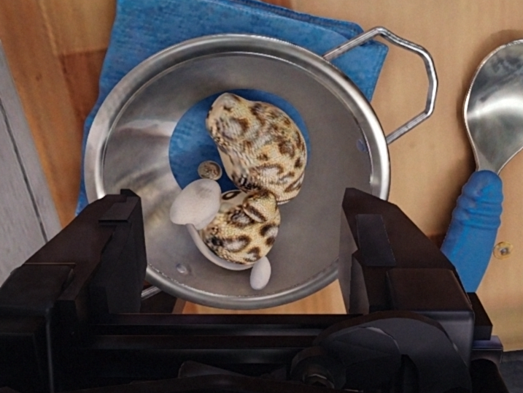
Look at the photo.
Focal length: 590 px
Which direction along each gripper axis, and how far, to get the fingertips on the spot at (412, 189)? right by 6.3 cm, then down by 2.6 cm, then forward by 8.4 cm
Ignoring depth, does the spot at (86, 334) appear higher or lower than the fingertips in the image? lower
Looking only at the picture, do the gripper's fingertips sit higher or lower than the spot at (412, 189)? lower
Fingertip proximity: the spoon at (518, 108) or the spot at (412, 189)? the spot at (412, 189)
